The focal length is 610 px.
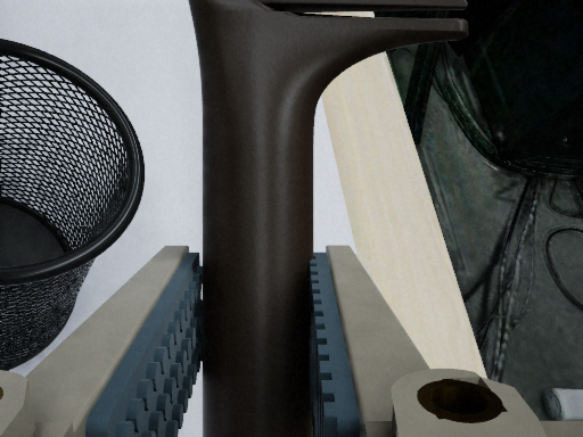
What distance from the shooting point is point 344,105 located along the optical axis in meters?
0.48

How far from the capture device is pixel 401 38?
0.10 metres

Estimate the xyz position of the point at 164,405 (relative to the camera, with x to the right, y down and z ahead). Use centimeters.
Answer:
(-1.5, 2.2, 7.2)

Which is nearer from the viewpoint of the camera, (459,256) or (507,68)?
(459,256)

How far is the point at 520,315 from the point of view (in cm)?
138.8

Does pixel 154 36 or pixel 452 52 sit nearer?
pixel 154 36

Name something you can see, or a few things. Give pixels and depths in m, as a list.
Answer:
- black mesh pen cup (29, 277): 0.169 m

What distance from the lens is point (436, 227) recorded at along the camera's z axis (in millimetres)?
455

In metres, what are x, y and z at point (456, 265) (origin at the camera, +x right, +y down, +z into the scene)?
(0.370, 0.106, 1.380)

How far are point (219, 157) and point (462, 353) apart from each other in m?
0.35

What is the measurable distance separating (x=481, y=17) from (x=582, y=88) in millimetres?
440

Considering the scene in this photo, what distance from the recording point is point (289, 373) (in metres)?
0.10

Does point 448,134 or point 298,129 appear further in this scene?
point 448,134

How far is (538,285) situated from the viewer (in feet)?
4.88

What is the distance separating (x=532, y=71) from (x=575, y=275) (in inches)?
21.01

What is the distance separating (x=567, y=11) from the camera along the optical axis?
4.759 feet

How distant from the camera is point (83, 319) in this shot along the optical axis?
0.891 feet

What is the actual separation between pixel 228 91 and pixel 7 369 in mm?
196
